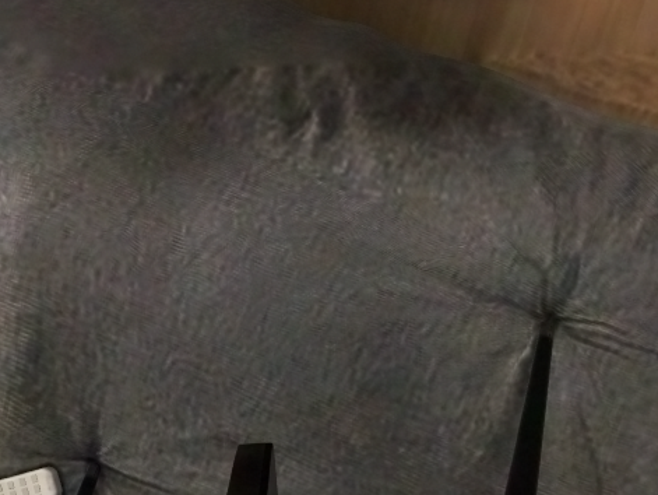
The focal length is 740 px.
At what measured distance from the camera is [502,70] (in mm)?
1208

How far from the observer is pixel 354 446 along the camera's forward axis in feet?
2.833

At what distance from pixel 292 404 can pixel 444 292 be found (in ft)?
0.729

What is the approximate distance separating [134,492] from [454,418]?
42.0cm

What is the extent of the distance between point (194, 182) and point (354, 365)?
0.897 ft

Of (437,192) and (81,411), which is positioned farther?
(81,411)

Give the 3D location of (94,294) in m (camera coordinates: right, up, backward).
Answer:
(-0.271, -0.056, -0.886)

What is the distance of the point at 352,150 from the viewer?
0.842m

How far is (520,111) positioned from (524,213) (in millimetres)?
180

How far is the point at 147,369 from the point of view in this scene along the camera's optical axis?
35.23 inches

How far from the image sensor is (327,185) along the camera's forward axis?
84.1 cm

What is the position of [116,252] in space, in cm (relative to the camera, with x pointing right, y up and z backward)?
(-24.2, -0.7, -87.6)

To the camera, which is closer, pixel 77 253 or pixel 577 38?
pixel 77 253

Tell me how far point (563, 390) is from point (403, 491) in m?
0.225

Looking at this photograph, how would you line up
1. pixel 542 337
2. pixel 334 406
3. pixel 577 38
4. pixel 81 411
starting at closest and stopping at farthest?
pixel 542 337, pixel 334 406, pixel 81 411, pixel 577 38

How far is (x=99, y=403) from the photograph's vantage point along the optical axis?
923 mm

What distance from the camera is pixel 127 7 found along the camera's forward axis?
0.945 metres

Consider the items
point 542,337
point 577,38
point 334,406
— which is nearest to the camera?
point 542,337

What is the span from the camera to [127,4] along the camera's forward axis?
0.950m

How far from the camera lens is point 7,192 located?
0.886 m

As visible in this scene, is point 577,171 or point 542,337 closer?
point 542,337

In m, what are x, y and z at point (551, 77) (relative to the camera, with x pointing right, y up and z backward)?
(0.358, 0.272, -1.198)

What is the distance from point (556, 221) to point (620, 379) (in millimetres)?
193
